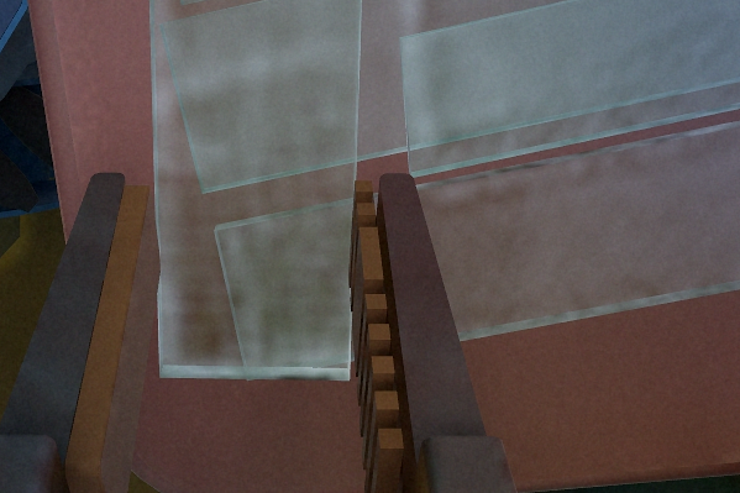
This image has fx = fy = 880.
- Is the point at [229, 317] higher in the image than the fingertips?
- No.
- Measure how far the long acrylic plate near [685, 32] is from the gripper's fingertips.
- Approx. 8.4 cm.
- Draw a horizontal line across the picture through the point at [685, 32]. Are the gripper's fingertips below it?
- Yes.
